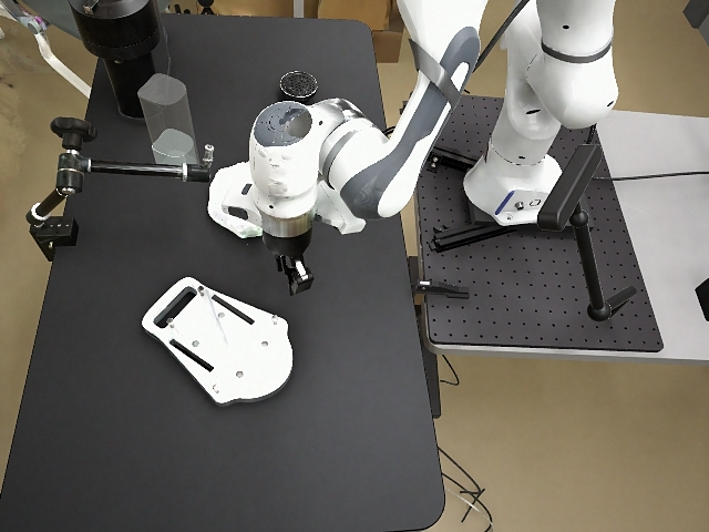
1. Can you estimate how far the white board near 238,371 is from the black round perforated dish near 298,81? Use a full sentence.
Going straight from the black round perforated dish near 298,81 to the white board near 238,371 covers 74.3 centimeters.
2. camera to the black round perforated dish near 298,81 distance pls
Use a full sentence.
The camera sees the black round perforated dish near 298,81 at a depth of 138.7 centimeters.
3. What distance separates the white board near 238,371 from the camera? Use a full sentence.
The estimated depth of the white board near 238,371 from the camera is 100.0 centimeters.
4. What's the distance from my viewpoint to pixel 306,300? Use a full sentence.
Measured from the camera, pixel 306,300 is 111.0 centimeters away.
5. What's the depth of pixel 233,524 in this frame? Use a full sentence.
From the viewpoint of this photo, pixel 233,524 is 89.1 centimeters away.
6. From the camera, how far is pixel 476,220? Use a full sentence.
Measured from the camera, pixel 476,220 is 119.2 centimeters away.
